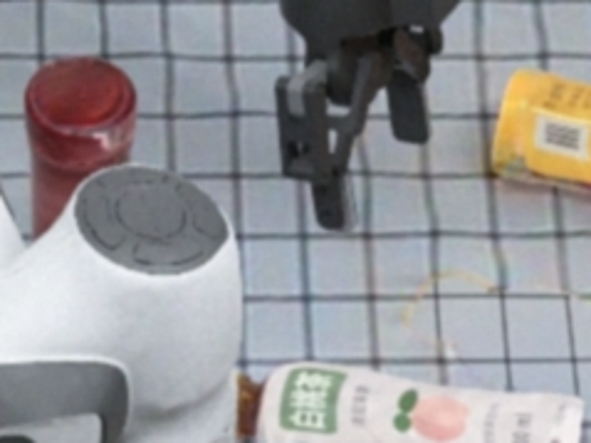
Query: I want to know how far the white bottle located at column 340, row 412 is from the camera.
Result: 228 cm.
Query: Depth to point column 38, row 441, please.
Result: 185 cm.
Query: What's farther from the viewpoint: point column 75, row 330 or point column 545, row 402?
Result: Point column 545, row 402.
Query: What's the camera depth reading for point column 409, row 48?
Result: 224 cm.
Query: If you measured from the camera, would point column 347, row 53 or point column 144, row 176 be closer?
Result: Point column 144, row 176.
Query: Tell me the distance between the camera and point column 233, row 320.
Result: 188 cm.
